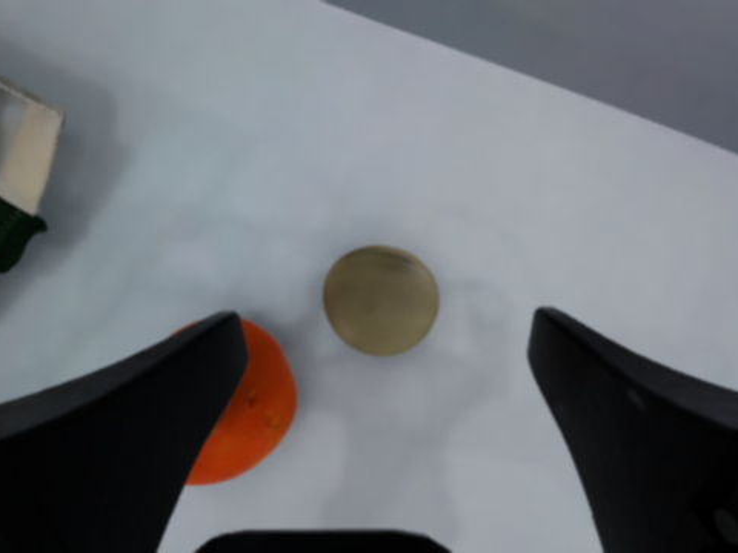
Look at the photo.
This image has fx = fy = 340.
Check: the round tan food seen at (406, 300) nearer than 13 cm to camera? No
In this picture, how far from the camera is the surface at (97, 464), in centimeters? Around 6.8 cm.
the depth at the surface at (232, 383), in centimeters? 11.5 cm.
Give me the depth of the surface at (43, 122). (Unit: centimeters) The surface at (43, 122) sits about 21.0 cm away.
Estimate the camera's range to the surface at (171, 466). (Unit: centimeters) Estimated at 8.8 cm.
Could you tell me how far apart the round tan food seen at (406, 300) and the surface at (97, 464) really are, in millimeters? Somewhere around 144 mm.
